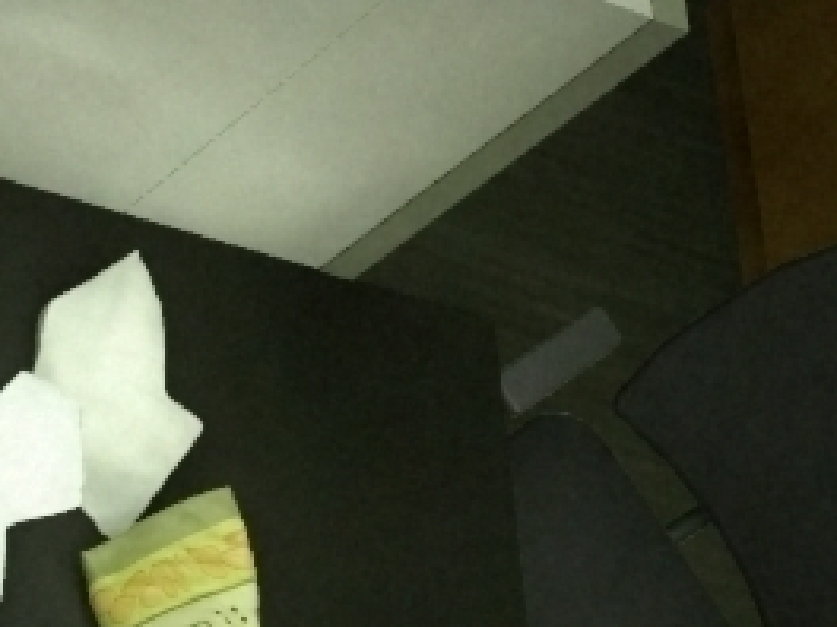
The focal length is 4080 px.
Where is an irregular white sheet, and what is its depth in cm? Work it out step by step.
Location: (106, 349)
Opposite edges: (75, 288), (155, 491)
Size in pixels = √((155 − 75)² + (491 − 288)²) = 218 px
Actual size ≈ 24.7 cm
Depth = focal length × actual size ÷ size in pixels = 4080 × 24.7 ÷ 218 = 462.3 cm
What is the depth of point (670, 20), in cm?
445.4
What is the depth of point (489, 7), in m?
4.402
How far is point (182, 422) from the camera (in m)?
4.636
